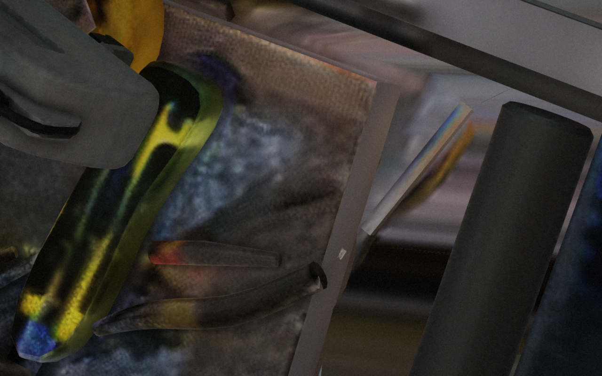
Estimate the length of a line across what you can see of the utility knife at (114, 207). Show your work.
Physical size ≈ 15.7 cm
Edge pixels: (24, 367), (194, 68)
Apparent size = sqrt((194 - 24)^2 + (367 - 68)^2) = 344 px
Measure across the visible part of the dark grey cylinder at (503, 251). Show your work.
Physical size ≈ 3.5 cm
Edge pixels: (456, 235), (547, 267)
Apparent size = sqrt((547 - 456)^2 + (267 - 235)^2) = 96 px
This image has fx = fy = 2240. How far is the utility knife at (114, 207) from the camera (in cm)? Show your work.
Depth = focal length * physical size / apparent size = 2240 * 15.7 / 344 = 102.2 cm
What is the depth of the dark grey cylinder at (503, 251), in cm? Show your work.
Depth = focal length * physical size / apparent size = 2240 * 3.5 / 96 = 81.7 cm
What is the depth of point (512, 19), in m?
0.793
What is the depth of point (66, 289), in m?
0.983
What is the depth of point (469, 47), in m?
0.807
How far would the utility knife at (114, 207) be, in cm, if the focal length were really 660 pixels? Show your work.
Depth = focal length * physical size / apparent size = 660 * 15.7 / 344 = 30.1 cm
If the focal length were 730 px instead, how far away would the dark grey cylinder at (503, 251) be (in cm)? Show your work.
Depth = focal length * physical size / apparent size = 730 * 3.5 / 96 = 26.6 cm
